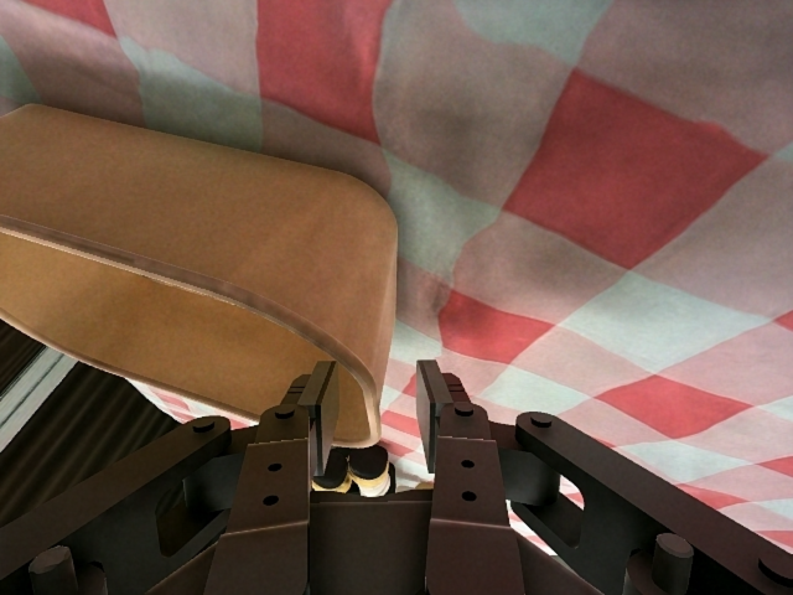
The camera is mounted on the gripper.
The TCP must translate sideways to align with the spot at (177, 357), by 9.5 cm to the left.
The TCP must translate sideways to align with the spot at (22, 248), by 14.2 cm to the left.
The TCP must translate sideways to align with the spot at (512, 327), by 5.1 cm to the right.
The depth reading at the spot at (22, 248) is 16.6 cm.
